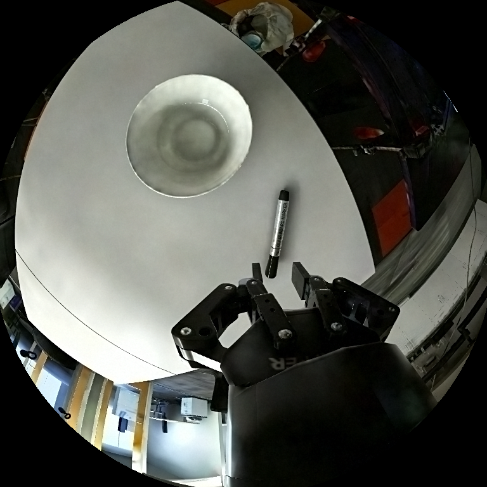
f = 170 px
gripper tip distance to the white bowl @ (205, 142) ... 166 millimeters
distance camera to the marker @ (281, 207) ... 226 millimeters
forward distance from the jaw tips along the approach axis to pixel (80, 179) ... 45 millimeters
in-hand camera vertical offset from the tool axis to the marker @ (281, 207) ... up: 56 millimeters
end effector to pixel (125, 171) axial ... 56 millimeters
